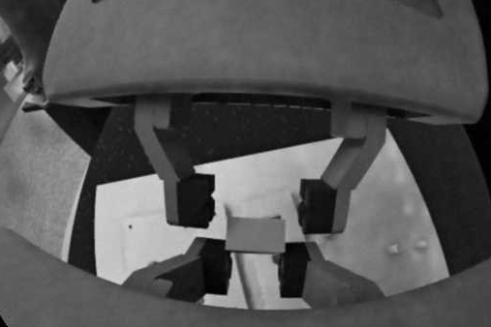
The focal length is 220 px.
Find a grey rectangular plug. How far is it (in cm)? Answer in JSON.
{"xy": [253, 238], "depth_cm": 7.2}
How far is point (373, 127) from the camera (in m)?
0.064
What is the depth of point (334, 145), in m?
0.243
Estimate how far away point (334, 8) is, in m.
0.053
